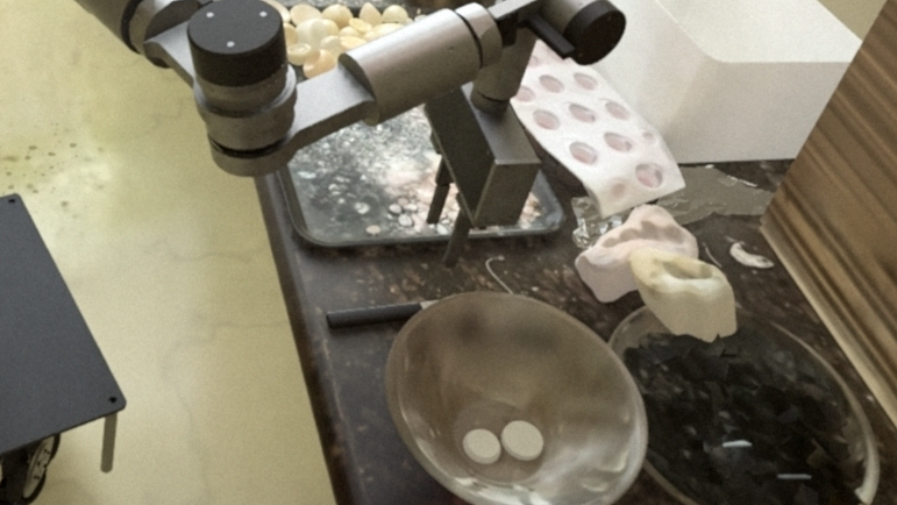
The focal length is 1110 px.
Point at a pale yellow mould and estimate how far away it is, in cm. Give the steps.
Pixel: (700, 290)
Endpoints: (636, 283), (735, 309)
Apparent span = √((735 - 636)² + (309 - 283)²) = 102 px
Real span ≈ 10.8 cm
Depth = focal length · real span / apparent span = 1110 · 10.8 / 102 = 117.5 cm
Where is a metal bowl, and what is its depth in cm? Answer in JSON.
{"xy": [531, 365], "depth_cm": 109.0}
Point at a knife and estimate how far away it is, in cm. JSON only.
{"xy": [412, 307], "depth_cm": 113.8}
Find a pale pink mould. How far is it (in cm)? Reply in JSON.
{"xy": [598, 270], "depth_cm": 118.3}
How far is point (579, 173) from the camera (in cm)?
130.8
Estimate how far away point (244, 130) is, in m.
0.734
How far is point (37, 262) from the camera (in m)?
1.885
